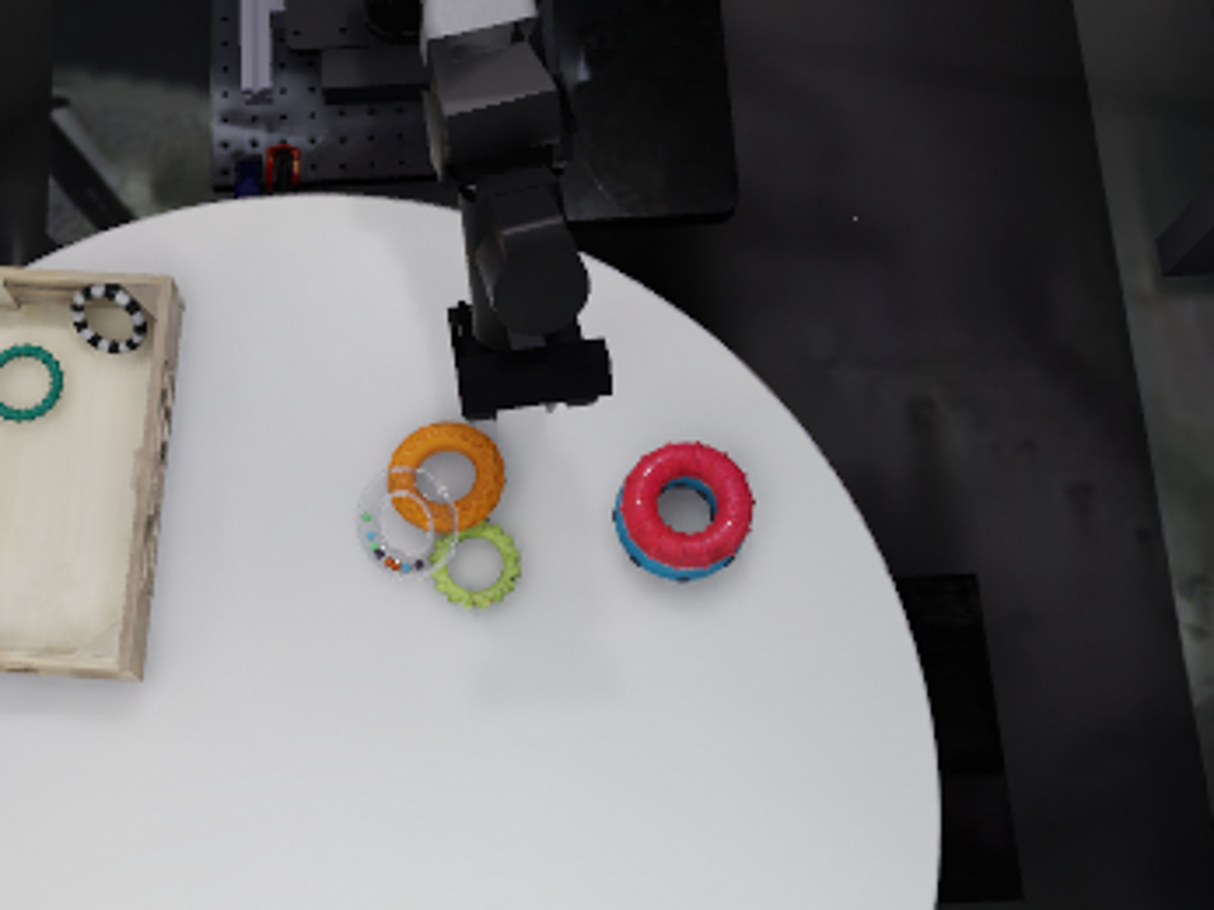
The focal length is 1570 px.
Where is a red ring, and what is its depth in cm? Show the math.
Location: (645, 512)
Edges: (658, 448), (716, 563)
Size in the image = sqrt((716 - 658)^2 + (563 - 448)^2) = 129 px
Actual size: about 9.2 cm
Distance from the camera = focal length * actual size / size in the image = 1570 * 9.2 / 129 = 112.0 cm
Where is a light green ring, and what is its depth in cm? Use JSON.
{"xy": [456, 593], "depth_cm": 115.2}
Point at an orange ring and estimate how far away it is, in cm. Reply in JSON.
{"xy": [477, 453], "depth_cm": 115.9}
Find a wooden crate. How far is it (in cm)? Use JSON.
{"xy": [36, 558], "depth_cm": 118.3}
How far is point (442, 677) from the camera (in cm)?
115.1
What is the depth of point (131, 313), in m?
1.179
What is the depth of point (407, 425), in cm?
119.8
